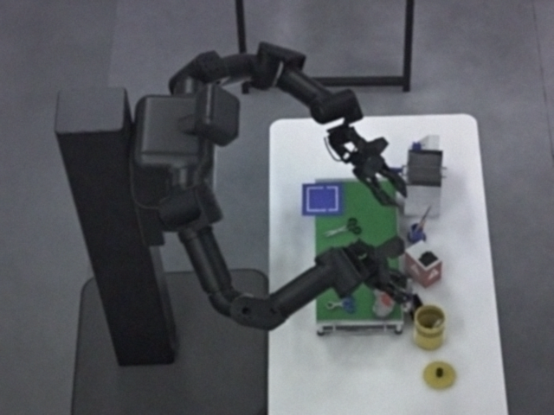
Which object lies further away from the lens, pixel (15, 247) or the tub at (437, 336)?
pixel (15, 247)

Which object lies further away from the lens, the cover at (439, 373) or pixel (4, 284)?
pixel (4, 284)

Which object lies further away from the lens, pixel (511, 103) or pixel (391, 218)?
pixel (511, 103)

